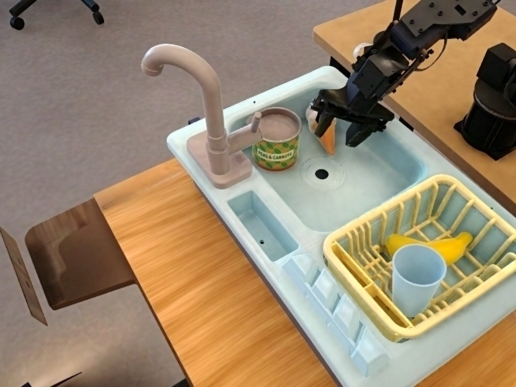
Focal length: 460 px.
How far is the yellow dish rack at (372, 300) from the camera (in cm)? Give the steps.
Actual size: about 13.4 cm
Edge pixels: (390, 199), (460, 308)
Apparent size = sqrt((460 - 390)^2 + (308 - 199)^2) = 130 px
Depth = focal length * actual size / apparent size = 460 * 13.4 / 130 = 47.4 cm
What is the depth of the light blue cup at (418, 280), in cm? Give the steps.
Actual size: about 4.6 cm
Edge pixels: (392, 280), (441, 280)
Apparent size = 441 - 392 = 49 px
Depth = focal length * actual size / apparent size = 460 * 4.6 / 49 = 43.2 cm
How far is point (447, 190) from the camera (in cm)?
53.7
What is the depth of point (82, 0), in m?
2.099
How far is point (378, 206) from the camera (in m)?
0.505
